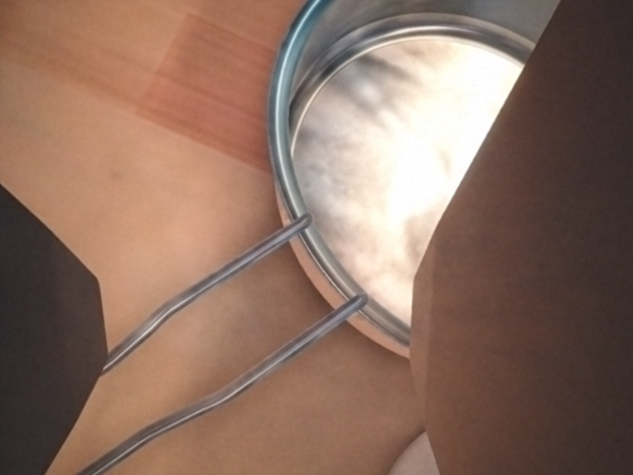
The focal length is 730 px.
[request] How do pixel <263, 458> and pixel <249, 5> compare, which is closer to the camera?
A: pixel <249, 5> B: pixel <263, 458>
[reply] B
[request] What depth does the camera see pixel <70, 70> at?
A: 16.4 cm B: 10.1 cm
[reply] A
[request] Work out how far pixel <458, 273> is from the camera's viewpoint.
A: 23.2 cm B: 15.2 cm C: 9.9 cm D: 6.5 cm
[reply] D
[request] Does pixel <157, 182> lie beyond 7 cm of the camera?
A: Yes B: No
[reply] A
